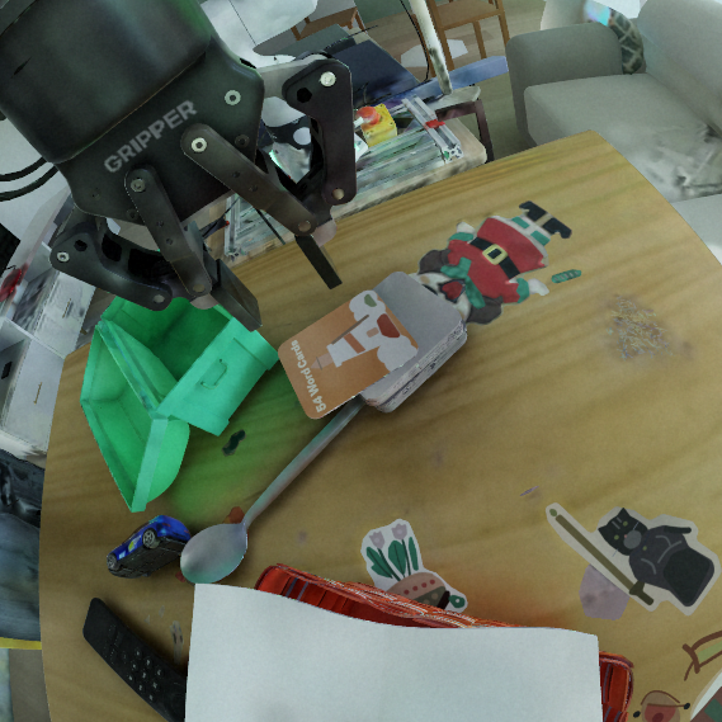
[request] Looking at this photo, what's the depth of the cushion located at x=631, y=51? Answer in a sentence.
[reply] From where the picture was taken, the cushion located at x=631, y=51 is about 1008mm away.
[request] How distant is the silver spoon located at x=218, y=560 from the black remote located at x=156, y=693? Answer in a sentence.
[reply] distance from the black remote located at x=156, y=693 to the silver spoon located at x=218, y=560 is roughly 112mm
[request] Compute the norm of the vector from the card located at x=311, y=367 to the cushion located at x=631, y=51. Answer in a sentence.
[reply] Going straight from the card located at x=311, y=367 to the cushion located at x=631, y=51 covers 1765mm.
[request] Would you say the card located at x=311, y=367 lies more than 100mm from where the camera is?
[reply] Yes
[request] Is the spot at x=386, y=635 more remote from the camera than the black remote located at x=156, y=693?
[reply] No
[request] Depth estimate for the silver spoon located at x=218, y=560, please. Answer in a sentence.
[reply] Seen from the camera, the silver spoon located at x=218, y=560 lies at a depth of 224mm.
[request] Is the spot at x=144, y=711 out past 400mm from the camera?
[reply] No
